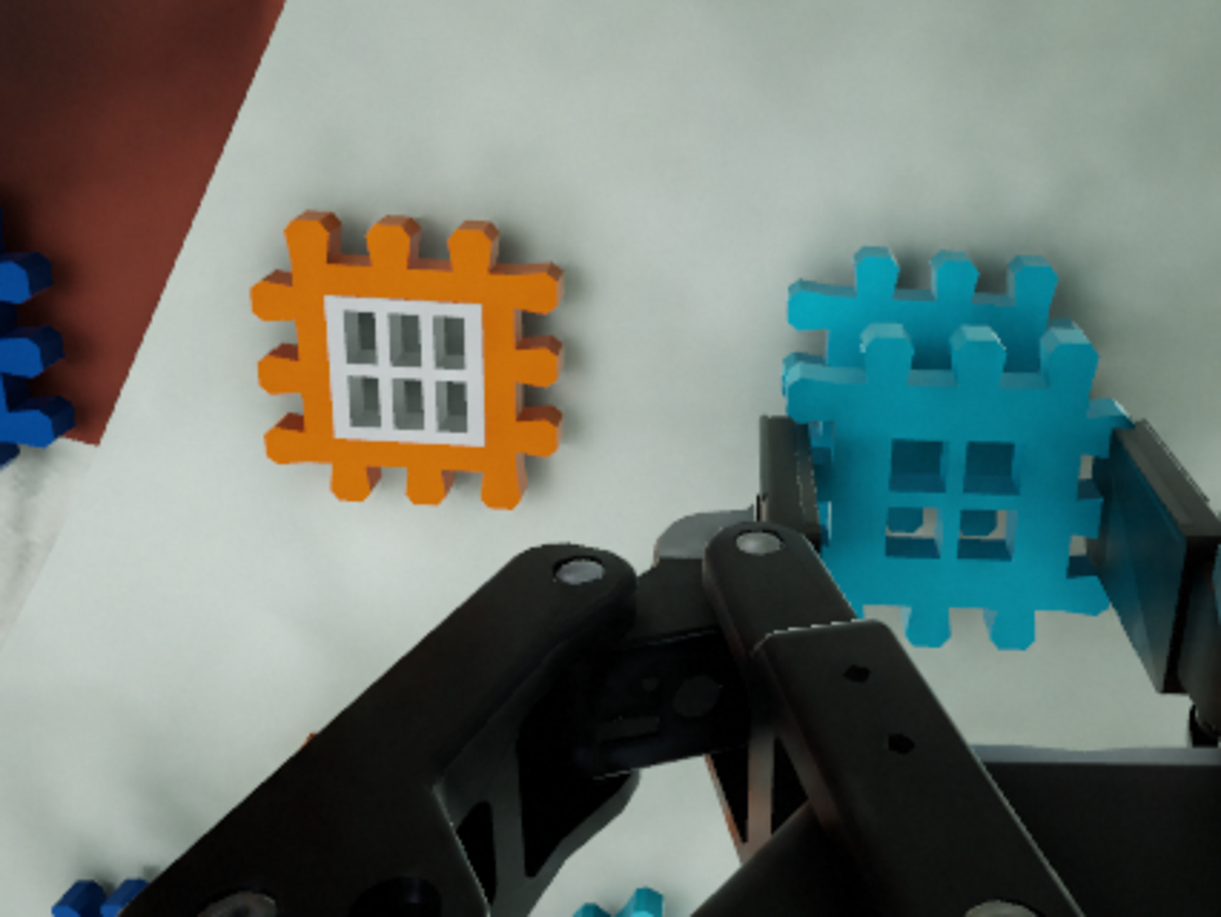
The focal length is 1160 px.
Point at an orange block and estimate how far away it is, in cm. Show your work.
Location: (405, 279)
Edges: (269, 351), (561, 369)
Size in pixels = sqrt((561 - 269)**2 + (369 - 351)**2) = 293 px
Physical size ~ 4.8 cm
Depth = focal length * physical size / size in pixels = 1160 * 4.8 / 293 = 19.0 cm
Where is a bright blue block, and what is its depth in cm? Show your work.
Location: (861, 416)
Edges: (956, 607), (961, 327)
Size in pixels = sqrt((961 - 956)**2 + (607 - 327)**2) = 280 px
Physical size ~ 4.2 cm
Depth = focal length * physical size / size in pixels = 1160 * 4.2 / 280 = 17.4 cm
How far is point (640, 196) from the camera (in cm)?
18.3
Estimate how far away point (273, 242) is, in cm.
18.5
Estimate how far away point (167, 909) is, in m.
0.07
